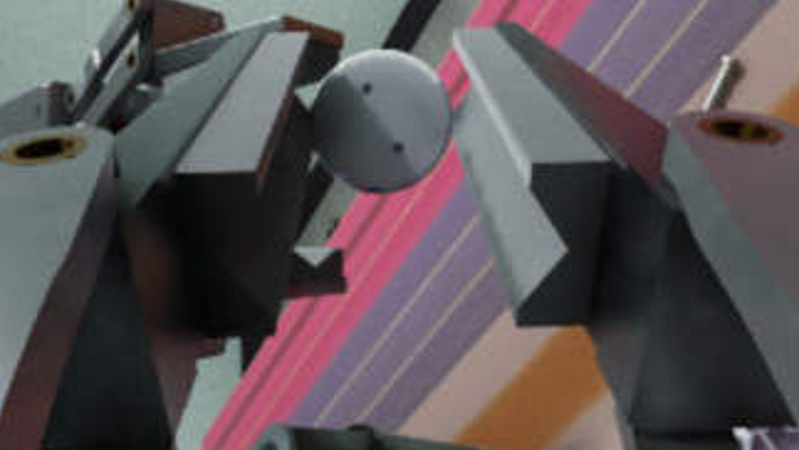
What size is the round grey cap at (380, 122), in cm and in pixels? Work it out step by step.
True size ~ 2.7 cm
Opposite edges: (380, 49), (380, 195)
Size in the image = 195 - 49 = 146 px
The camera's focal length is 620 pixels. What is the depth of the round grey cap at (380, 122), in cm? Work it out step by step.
Distance = focal length * true size / size in the image = 620 * 2.7 / 146 = 11.5 cm
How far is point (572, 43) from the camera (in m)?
0.438
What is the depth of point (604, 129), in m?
0.063
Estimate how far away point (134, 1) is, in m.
0.197
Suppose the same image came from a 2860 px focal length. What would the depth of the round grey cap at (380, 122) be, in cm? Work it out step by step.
Distance = focal length * true size / size in the image = 2860 * 2.7 / 146 = 52.9 cm
